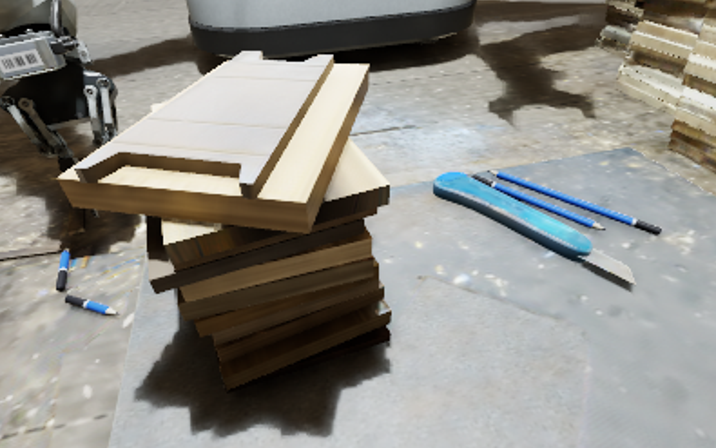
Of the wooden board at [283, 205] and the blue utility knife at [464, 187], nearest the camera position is the wooden board.
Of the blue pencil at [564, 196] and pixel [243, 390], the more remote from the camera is the blue pencil at [564, 196].
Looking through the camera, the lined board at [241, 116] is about 8.3 inches away.
